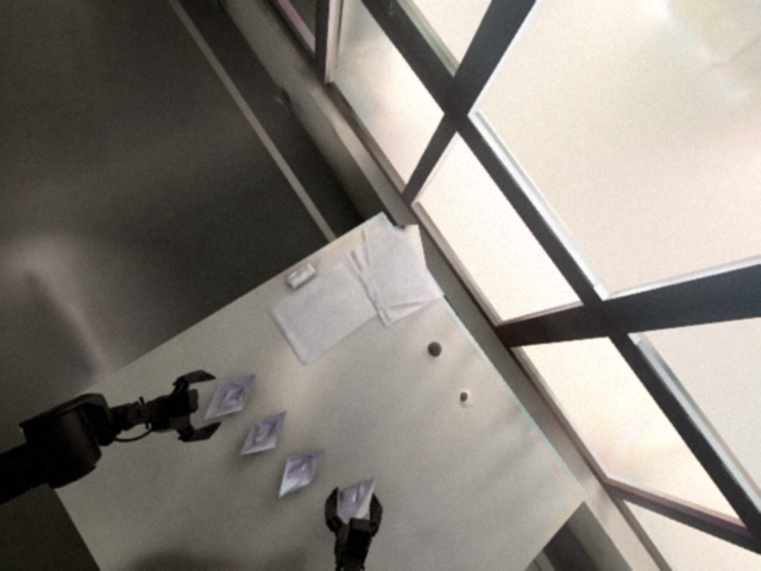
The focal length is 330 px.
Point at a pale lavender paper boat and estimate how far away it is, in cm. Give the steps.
Pixel: (307, 463)
Edges: (285, 465), (312, 477)
Size in pixels = √((312 − 285)² + (477 − 465)²) = 30 px
Actual size ≈ 8.6 cm
Distance from the camera = focal length × actual size / size in pixels = 330 × 8.6 / 30 = 94.6 cm
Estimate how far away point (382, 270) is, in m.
1.187
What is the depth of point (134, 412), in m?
0.662
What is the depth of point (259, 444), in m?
0.974
